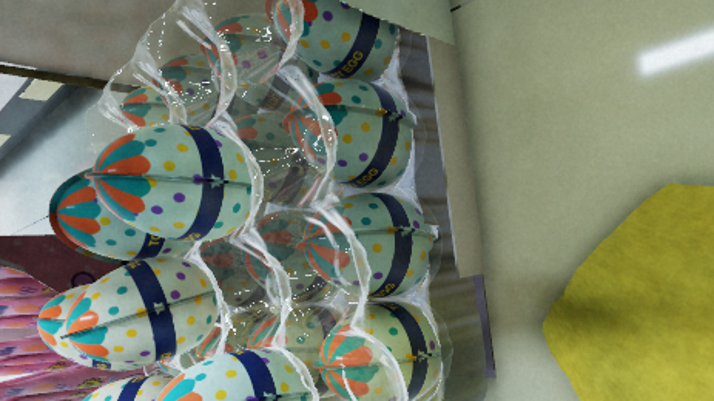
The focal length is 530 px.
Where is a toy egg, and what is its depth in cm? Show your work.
Location: (145, 187)
Endpoints: (168, 124), (168, 238)
Size in pixels = 238 - 124 = 114 px
True size ~ 4.5 cm
Depth = focal length * true size / size in pixels = 530 * 4.5 / 114 = 20.9 cm
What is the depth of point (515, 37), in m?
0.24
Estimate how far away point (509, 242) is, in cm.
25.0
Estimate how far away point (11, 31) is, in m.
0.28
